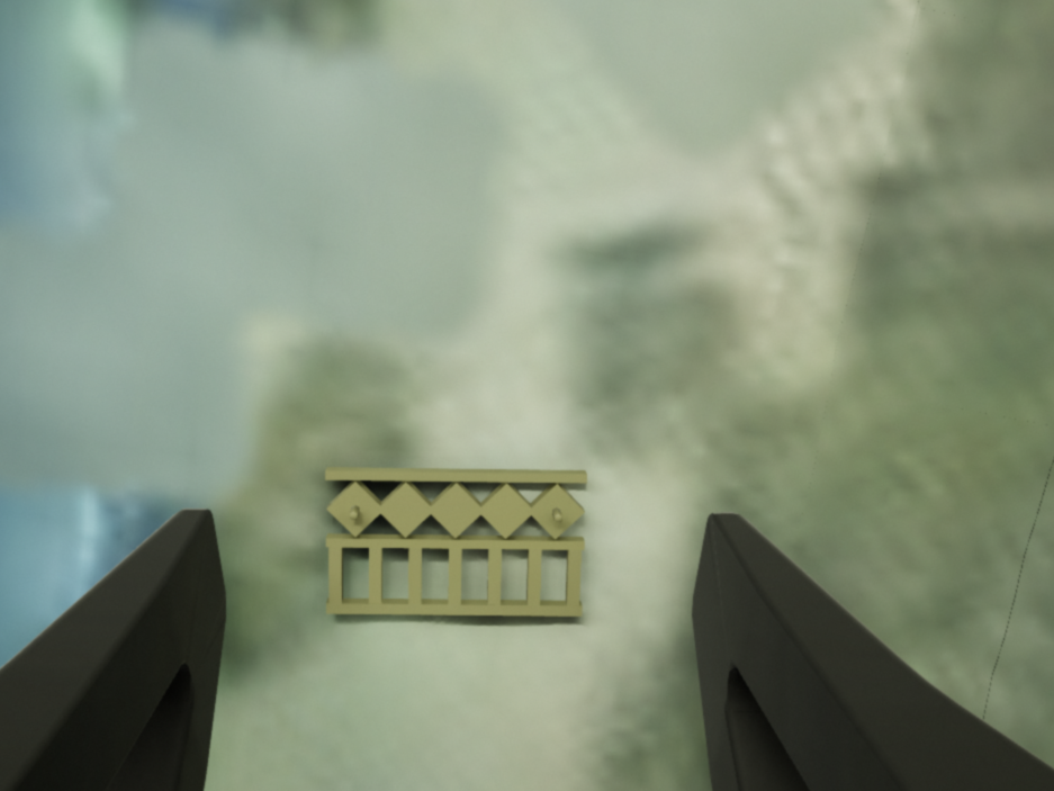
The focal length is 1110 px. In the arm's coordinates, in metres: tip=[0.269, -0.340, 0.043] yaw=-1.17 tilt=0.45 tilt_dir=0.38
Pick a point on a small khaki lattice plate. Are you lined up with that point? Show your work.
Small khaki lattice plate: pixel (399, 509)
Spot straight below the gripper: (459, 530)
Offset right in the image ≈ -0.006 m
Offset up in the image ≈ 0.003 m
Image right, in the arm's axes = (cos(yaw), sin(yaw)) = (cos(-1.17), sin(-1.17)) = (0.390, -0.921)
Image up, in the arm's axes = (-sin(yaw), cos(yaw)) = (0.921, 0.390)
Move = offset right × image right + offset up × image up = -0.006 × (0.390, -0.921) + 0.003 × (0.921, 0.390) = (0.000, 0.007) m
Target = tip + move = (0.269, -0.340) + (0.000, 0.007) = (0.269, -0.333) m
Distance to move = √(0.000² + 0.007²) = 0.007 m
Lined up (within 0.02 m)? 0.007 < 0.02, so yes
